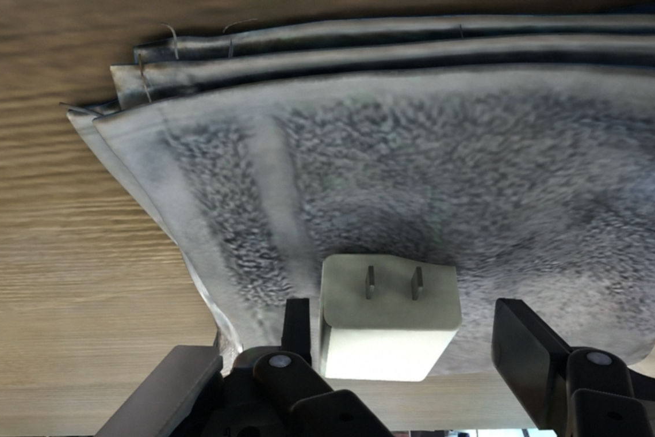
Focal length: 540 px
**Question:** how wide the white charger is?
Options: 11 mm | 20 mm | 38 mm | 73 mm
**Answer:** 38 mm

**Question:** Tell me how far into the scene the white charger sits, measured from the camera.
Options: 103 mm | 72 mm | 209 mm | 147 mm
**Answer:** 147 mm

